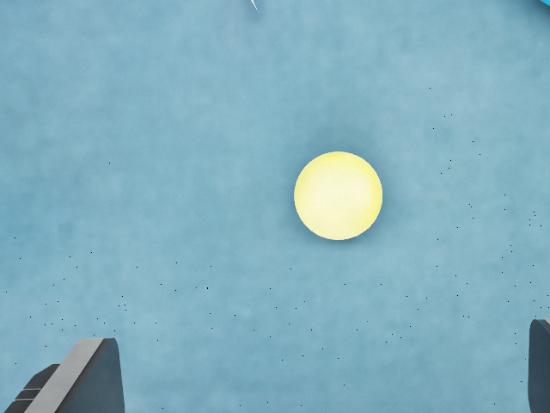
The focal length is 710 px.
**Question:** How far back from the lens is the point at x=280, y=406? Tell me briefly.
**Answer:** Relative to the camera, the point at x=280, y=406 sits at a depth of 45.0cm.

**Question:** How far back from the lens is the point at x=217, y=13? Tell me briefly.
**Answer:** Relative to the camera, the point at x=217, y=13 sits at a depth of 43.3cm.

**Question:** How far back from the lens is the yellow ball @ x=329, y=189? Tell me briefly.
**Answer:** Relative to the camera, the yellow ball @ x=329, y=189 sits at a depth of 38.6cm.

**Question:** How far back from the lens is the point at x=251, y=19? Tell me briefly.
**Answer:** Relative to the camera, the point at x=251, y=19 sits at a depth of 43.2cm.

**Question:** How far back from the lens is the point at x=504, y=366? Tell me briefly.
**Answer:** Relative to the camera, the point at x=504, y=366 sits at a depth of 43.7cm.

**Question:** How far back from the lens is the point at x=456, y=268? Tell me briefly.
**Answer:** Relative to the camera, the point at x=456, y=268 sits at a depth of 43.4cm.

